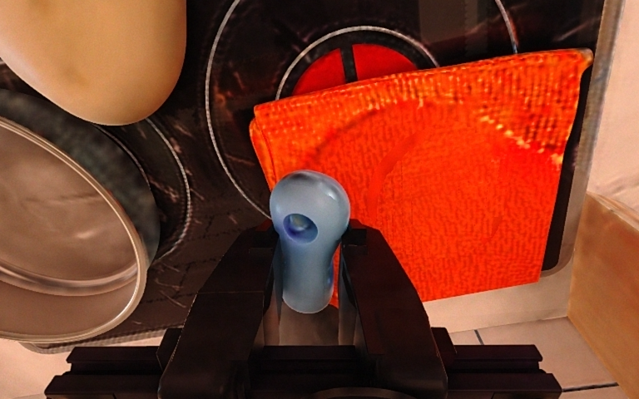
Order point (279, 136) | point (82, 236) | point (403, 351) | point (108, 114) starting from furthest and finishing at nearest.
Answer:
point (82, 236) → point (279, 136) → point (108, 114) → point (403, 351)

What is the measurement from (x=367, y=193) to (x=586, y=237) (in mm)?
98

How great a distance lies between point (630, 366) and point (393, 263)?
0.130m

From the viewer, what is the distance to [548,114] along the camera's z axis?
0.112 m

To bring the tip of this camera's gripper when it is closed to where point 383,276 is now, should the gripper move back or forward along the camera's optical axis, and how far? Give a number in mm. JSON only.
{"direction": "back", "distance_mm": 30}

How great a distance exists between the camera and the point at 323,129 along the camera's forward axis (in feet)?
0.371

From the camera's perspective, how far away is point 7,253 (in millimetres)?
148

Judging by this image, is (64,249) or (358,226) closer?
(358,226)

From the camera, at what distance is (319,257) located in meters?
0.097

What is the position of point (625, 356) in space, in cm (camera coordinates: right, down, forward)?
(12.4, 6.4, 13.9)

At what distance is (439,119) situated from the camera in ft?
0.373

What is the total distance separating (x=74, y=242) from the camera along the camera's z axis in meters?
0.146

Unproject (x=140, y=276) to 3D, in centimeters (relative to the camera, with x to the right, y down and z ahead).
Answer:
(-6.2, 2.7, 11.9)

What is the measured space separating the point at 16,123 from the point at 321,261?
90mm

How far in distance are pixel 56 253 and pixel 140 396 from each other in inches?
4.56

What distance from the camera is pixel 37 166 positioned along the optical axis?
128 mm

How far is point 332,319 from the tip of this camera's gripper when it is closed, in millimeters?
26

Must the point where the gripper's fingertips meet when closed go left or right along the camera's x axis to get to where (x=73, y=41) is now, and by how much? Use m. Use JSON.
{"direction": "left", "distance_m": 0.050}

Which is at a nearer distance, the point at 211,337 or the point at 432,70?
the point at 211,337

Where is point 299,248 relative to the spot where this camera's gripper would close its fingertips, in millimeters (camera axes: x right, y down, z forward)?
(-3, -3, -14)

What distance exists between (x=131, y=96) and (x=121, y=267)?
3.77 inches

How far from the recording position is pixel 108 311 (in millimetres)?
139

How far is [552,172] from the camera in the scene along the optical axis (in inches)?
4.83

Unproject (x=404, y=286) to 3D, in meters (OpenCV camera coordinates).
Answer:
(0.019, 0.019, 0.076)

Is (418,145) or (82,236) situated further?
(82,236)

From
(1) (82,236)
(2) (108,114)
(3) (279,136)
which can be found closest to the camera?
(2) (108,114)

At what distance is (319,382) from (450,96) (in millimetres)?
90
